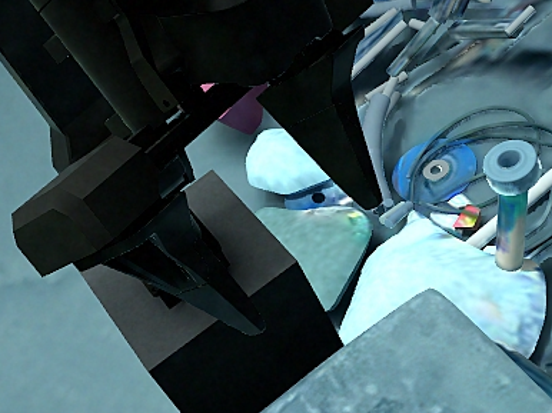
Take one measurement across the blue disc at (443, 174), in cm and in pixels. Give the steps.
True span ≈ 8.8 cm
Opposite edges: (413, 195), (474, 154)
Span in pixels = √((474 - 413)² + (195 - 154)²) = 73 px
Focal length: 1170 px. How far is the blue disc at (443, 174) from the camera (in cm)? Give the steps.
Depth = focal length × true span / span in pixels = 1170 × 8.8 / 73 = 141.0 cm
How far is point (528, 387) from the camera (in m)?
0.740
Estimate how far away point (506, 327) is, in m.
1.190
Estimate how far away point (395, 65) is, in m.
1.447
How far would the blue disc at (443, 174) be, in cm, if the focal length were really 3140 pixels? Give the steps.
Depth = focal length × true span / span in pixels = 3140 × 8.8 / 73 = 378.5 cm
